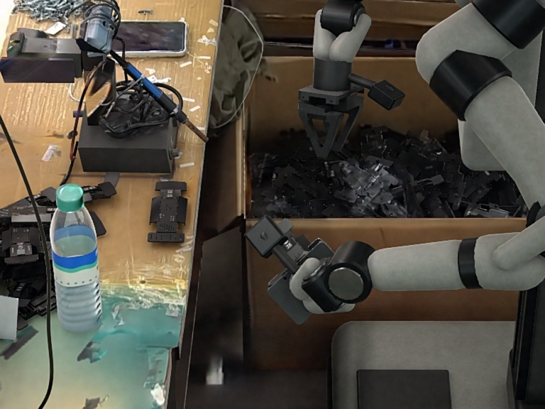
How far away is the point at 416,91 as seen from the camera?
12.630ft

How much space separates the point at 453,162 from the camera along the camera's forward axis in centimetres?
377.7

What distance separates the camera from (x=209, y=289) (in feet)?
12.730

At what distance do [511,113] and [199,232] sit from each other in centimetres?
103.1

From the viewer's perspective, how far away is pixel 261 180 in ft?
12.659

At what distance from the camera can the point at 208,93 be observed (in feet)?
10.259

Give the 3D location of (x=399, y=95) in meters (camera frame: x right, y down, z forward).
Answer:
(0.184, -0.158, 3.106)

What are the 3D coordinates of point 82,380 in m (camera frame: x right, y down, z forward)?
(-0.240, 0.223, 2.702)

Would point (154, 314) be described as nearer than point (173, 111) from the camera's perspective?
Yes

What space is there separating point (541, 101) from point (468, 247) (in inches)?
13.40

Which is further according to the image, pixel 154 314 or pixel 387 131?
pixel 387 131

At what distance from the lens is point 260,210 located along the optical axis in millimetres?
3629

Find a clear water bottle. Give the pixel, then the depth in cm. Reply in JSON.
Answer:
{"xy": [81, 281], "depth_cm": 269.8}

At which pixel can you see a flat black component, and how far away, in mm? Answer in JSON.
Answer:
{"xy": [170, 209], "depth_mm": 2917}

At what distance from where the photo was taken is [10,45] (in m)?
2.915

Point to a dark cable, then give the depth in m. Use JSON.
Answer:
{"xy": [151, 123], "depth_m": 2.976}

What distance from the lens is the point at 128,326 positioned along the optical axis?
2772 millimetres

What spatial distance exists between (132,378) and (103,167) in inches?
15.73

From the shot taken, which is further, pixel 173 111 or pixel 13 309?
pixel 173 111

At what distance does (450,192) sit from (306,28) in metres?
0.422
